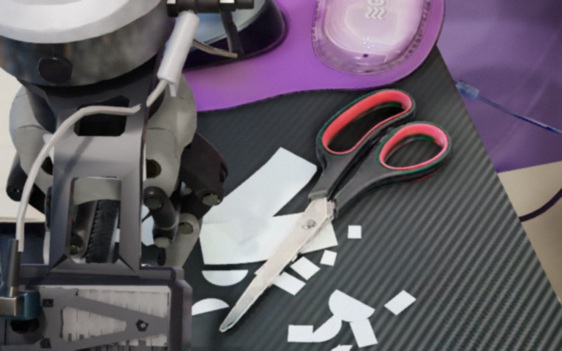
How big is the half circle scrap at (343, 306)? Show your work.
Real span: about 2.1 cm
Edge pixels: (329, 299), (366, 318)
Span in pixels = sqrt((366 - 329)^2 + (318 - 299)^2) = 42 px
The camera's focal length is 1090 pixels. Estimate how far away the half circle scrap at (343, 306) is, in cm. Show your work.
Distance from the camera = focal length * real span / span in pixels = 1090 * 2.1 / 42 = 54.5 cm
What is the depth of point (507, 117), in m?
1.60
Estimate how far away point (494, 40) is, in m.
1.49
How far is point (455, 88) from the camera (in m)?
0.63
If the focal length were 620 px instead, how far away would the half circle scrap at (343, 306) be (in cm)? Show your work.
Distance from the camera = focal length * real span / span in pixels = 620 * 2.1 / 42 = 31.0 cm
